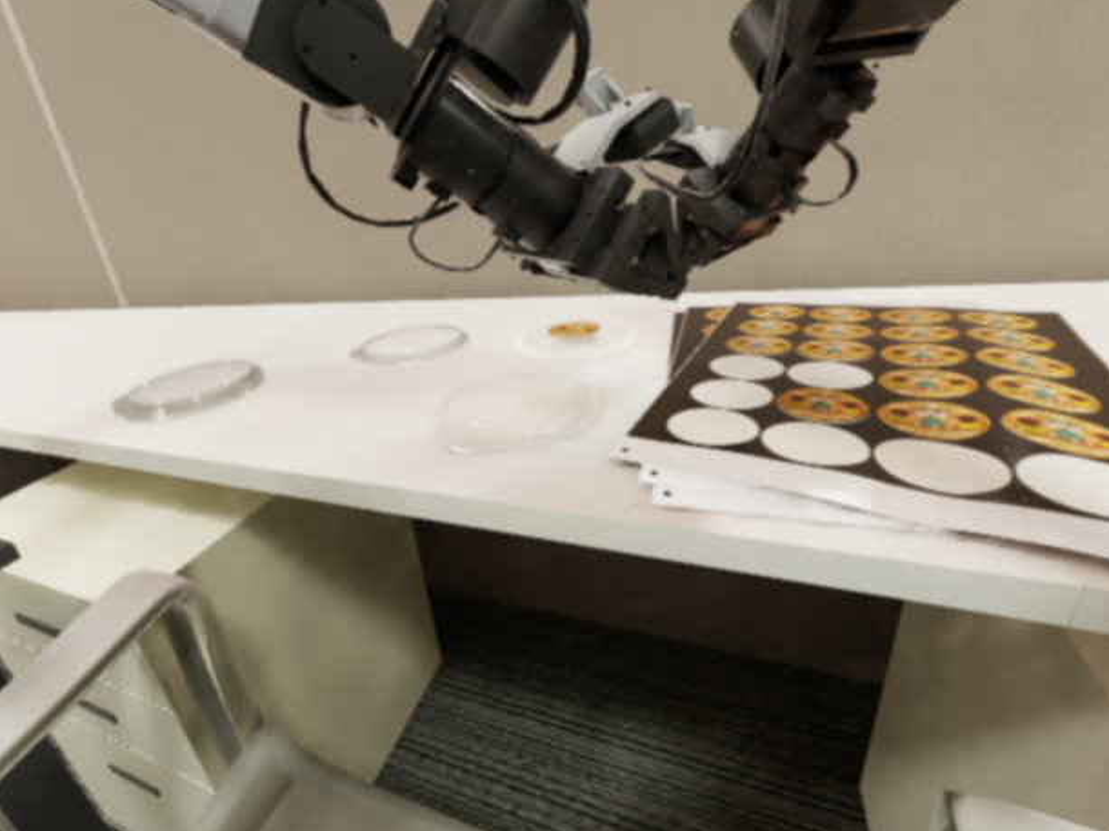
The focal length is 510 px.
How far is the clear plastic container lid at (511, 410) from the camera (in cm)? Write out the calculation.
Actual size ≈ 15.2 cm
Endpoints: (434, 420), (599, 400)
Apparent size = √((599 − 434)² + (420 − 400)²) = 166 px
Distance = focal length × actual size ÷ apparent size = 510 × 15.2 ÷ 166 = 46.7 cm
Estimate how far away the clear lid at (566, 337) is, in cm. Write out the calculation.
Actual size ≈ 14.4 cm
Endpoints: (518, 337), (636, 337)
Apparent size = 636 − 518 = 118 px
Distance = focal length × actual size ÷ apparent size = 510 × 14.4 ÷ 118 = 62.2 cm
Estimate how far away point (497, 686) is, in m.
1.023
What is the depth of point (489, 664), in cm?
107.1
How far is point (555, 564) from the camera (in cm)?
111.5
